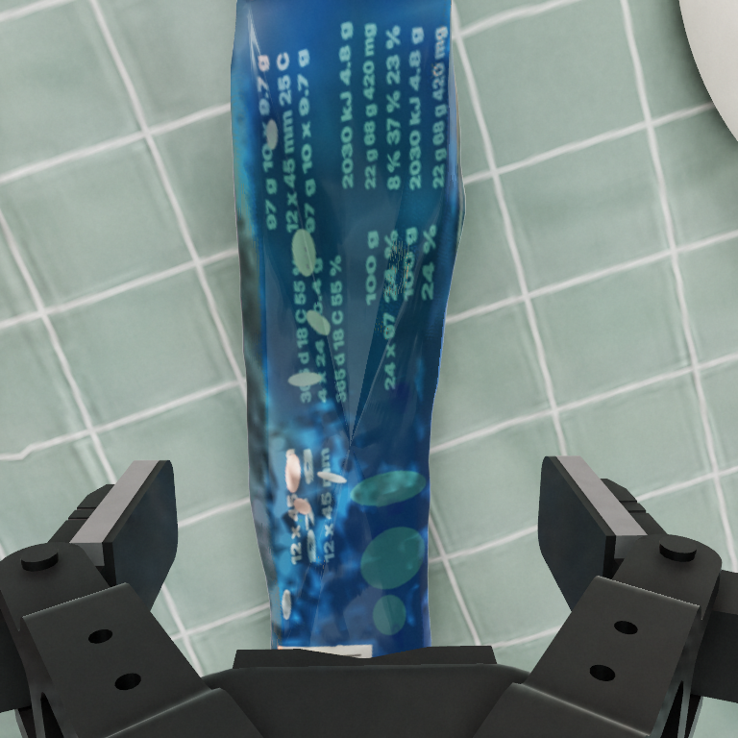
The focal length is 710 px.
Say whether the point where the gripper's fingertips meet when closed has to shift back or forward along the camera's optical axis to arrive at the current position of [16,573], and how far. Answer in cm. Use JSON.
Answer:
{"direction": "back", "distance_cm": 5.3}

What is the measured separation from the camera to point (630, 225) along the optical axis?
215 mm

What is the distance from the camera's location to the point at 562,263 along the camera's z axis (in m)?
0.217

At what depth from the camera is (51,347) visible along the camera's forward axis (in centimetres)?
21.3

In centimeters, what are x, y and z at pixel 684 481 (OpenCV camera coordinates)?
(10.6, 3.8, 23.7)

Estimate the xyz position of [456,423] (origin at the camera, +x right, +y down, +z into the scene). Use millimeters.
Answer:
(28, 17, 226)

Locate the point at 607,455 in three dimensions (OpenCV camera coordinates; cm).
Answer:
(7.9, 2.9, 23.3)

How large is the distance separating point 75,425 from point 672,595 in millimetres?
182

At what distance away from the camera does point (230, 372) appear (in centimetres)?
22.1

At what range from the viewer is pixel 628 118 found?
0.680 ft

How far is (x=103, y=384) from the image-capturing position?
217 millimetres

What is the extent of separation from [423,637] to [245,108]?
0.155m

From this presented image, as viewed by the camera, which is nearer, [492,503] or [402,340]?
[402,340]

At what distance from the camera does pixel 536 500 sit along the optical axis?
0.771 ft

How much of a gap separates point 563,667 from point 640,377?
171mm

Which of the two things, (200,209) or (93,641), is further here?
(200,209)

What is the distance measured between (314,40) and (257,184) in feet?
0.109

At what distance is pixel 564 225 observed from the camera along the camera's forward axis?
214 millimetres

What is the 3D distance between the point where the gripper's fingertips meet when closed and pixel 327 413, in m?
0.035

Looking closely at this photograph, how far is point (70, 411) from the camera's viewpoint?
21.9 cm

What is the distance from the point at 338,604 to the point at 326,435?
0.054 m

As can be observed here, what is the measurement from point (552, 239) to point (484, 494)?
8.4 centimetres

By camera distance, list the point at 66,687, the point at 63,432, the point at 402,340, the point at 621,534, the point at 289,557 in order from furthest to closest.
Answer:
1. the point at 63,432
2. the point at 289,557
3. the point at 402,340
4. the point at 621,534
5. the point at 66,687

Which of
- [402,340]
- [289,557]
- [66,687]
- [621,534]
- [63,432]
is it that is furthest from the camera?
[63,432]

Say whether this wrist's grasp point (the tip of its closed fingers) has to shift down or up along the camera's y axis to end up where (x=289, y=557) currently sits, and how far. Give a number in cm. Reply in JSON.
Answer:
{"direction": "down", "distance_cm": 2.6}

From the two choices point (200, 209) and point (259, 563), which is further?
point (259, 563)

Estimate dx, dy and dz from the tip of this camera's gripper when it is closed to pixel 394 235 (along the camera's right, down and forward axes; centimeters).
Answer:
(0.8, -5.8, 1.3)
